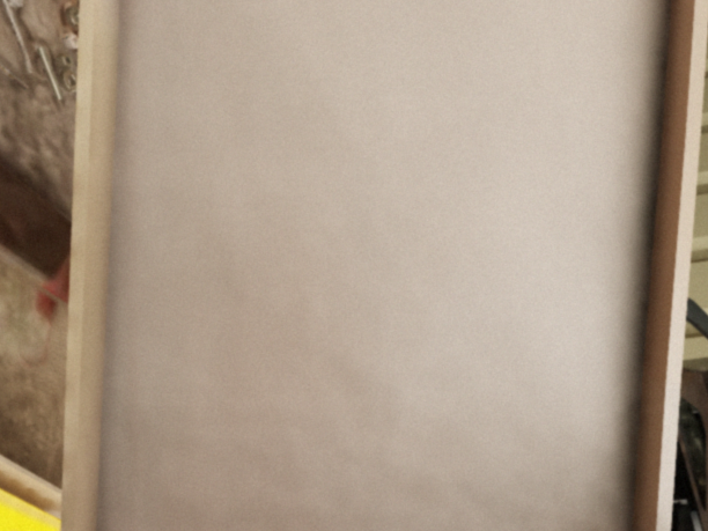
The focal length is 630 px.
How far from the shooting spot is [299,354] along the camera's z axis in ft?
0.30

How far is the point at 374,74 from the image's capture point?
0.303ft

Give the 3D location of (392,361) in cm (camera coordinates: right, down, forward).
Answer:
(0.6, 1.4, 9.3)

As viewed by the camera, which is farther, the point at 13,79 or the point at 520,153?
the point at 13,79

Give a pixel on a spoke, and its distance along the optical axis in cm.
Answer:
[22,44], 31.5 cm

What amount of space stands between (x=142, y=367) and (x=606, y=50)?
8.3cm

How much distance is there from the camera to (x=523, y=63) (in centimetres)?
9.2

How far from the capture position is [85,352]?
0.09m

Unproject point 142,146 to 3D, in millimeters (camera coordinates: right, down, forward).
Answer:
(-31, -18, 93)

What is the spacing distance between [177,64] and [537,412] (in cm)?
7.4

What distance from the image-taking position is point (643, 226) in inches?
3.67

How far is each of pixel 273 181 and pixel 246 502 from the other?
0.05 m

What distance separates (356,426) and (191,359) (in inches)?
1.04

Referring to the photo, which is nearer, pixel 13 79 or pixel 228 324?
pixel 228 324

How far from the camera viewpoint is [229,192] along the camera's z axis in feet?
0.30

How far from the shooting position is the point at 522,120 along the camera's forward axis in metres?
0.09

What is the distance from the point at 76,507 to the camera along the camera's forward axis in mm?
87
